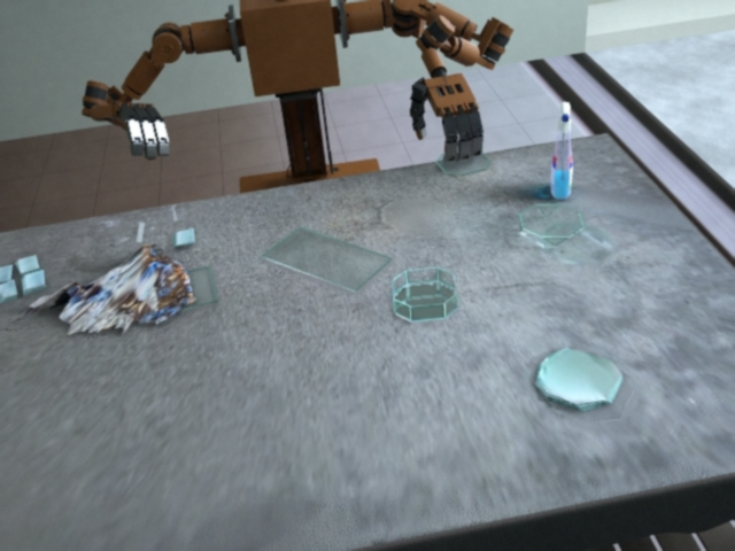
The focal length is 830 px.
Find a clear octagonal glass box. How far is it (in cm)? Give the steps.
Location: (441, 300)
Endpoints: (392, 297), (455, 291)
Apparent size = √((455 - 392)² + (297 - 291)²) = 63 px
Real size ≈ 14.5 cm
Distance = focal length · real size / apparent size = 830 · 14.5 / 63 = 191.0 cm
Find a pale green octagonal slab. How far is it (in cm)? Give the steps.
Location: (571, 365)
Endpoints: (542, 367), (612, 388)
Apparent size = √((612 - 542)² + (388 - 367)²) = 73 px
Real size ≈ 14.1 cm
Distance = focal length · real size / apparent size = 830 · 14.1 / 73 = 160.3 cm
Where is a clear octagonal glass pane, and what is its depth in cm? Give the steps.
Location: (479, 165)
Endpoints: (437, 165), (490, 163)
Apparent size = √((490 - 437)² + (165 - 163)²) = 53 px
Real size ≈ 15.1 cm
Distance = focal length · real size / apparent size = 830 · 15.1 / 53 = 236.5 cm
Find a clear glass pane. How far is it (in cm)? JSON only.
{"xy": [204, 281], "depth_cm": 203.9}
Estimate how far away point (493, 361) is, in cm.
172.6
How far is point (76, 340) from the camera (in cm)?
190.3
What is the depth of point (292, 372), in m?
1.75
